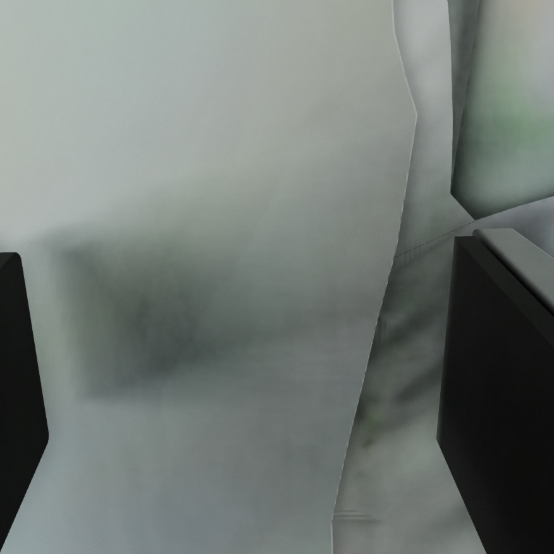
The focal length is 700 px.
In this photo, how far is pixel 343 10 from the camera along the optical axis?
0.074 meters

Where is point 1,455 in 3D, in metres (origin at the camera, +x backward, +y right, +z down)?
(-0.063, -0.025, 0.016)

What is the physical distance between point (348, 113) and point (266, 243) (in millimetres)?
18

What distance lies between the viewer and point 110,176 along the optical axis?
79mm

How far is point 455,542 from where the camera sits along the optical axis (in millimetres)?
118

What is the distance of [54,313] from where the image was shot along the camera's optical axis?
0.085 m

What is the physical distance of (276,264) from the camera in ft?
0.292

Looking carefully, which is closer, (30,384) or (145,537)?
(30,384)

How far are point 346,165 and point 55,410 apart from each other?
0.162ft

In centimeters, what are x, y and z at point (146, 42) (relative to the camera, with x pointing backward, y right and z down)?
(-7.2, -1.4, -2.4)

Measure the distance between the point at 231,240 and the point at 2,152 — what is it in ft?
0.091

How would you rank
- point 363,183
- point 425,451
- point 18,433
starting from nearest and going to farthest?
point 18,433 → point 363,183 → point 425,451

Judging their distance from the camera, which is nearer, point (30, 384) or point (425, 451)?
point (30, 384)

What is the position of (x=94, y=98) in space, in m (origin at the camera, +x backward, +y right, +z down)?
(-0.075, -0.020, -0.019)

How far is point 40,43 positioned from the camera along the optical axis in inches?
2.86

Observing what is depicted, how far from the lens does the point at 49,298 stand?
84 mm

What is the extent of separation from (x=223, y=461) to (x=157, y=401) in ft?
0.048

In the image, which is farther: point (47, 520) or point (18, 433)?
point (47, 520)

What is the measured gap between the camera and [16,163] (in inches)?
3.06

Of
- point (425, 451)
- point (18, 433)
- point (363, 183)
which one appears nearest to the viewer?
point (18, 433)

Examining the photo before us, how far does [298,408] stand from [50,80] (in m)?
0.054

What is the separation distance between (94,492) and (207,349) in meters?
0.028

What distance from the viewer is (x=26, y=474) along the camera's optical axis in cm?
6.9
